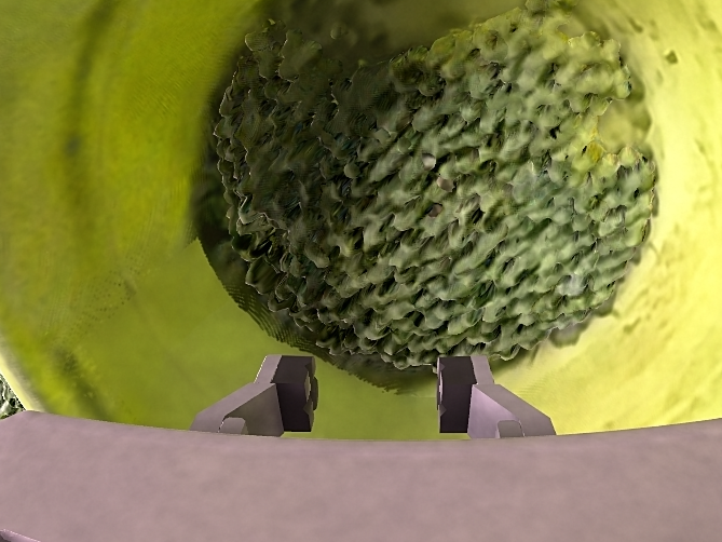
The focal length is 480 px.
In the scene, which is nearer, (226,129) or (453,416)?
(453,416)

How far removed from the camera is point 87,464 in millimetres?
84

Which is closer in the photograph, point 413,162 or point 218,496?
point 218,496

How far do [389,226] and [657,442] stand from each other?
0.776 feet

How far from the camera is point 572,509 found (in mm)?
71

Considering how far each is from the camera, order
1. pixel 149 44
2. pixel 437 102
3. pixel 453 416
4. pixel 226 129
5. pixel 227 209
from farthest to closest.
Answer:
pixel 227 209, pixel 226 129, pixel 437 102, pixel 149 44, pixel 453 416

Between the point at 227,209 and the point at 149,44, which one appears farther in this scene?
the point at 227,209

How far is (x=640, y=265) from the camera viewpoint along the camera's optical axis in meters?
0.313

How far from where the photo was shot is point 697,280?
0.857 feet

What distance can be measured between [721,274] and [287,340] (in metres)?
0.310

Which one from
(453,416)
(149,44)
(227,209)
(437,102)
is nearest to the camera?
(453,416)

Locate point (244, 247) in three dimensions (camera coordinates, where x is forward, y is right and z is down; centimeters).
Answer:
(33.1, -8.2, -1.7)

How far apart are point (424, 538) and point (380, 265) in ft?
0.812

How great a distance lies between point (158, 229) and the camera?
0.954 ft

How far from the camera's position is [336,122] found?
0.967ft

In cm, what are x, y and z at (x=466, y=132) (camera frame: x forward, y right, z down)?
(28.6, 6.5, -8.8)

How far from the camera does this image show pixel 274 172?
30.0 cm

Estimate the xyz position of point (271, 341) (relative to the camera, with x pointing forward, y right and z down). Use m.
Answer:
(0.348, -0.067, 0.052)

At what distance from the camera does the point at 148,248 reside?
0.927 feet

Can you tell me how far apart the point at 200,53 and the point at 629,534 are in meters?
0.311

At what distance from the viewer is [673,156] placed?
0.275m

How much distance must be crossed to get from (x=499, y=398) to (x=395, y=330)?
0.220 m

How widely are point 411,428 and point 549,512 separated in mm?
270
